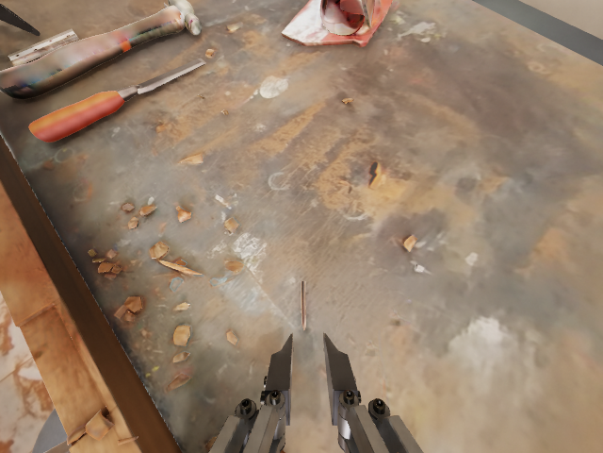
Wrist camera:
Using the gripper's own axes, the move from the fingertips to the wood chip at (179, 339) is 119mm to the left, 23mm down and 27mm forward.
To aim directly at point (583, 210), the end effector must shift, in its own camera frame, up.
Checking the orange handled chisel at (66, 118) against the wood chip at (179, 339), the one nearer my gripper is the wood chip.
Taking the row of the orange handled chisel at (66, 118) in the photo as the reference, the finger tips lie below it.
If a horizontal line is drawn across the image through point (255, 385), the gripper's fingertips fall above it.
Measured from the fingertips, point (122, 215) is 245mm away.
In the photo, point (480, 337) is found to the right of the gripper.
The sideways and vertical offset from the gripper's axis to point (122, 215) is 212mm to the left and 89mm up.
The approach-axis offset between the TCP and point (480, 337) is 33mm.
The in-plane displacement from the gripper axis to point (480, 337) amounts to 168mm to the right and 25mm down.
